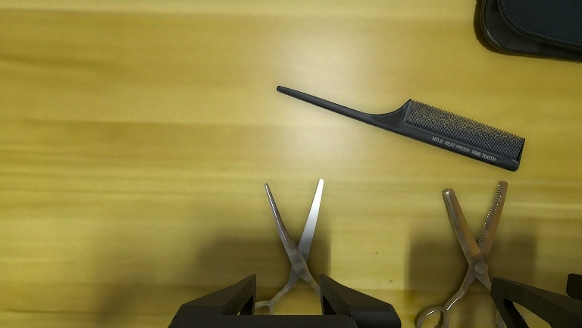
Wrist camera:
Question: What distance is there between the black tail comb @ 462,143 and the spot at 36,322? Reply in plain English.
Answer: That's roughly 390 millimeters.

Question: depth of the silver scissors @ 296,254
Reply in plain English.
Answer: Its depth is about 228 millimeters.

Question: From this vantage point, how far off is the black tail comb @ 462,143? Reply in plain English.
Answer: About 215 millimeters.

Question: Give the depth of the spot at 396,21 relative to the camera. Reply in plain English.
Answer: Approximately 204 millimeters.

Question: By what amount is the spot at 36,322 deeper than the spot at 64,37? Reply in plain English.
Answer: Roughly 40 millimeters farther from the camera.

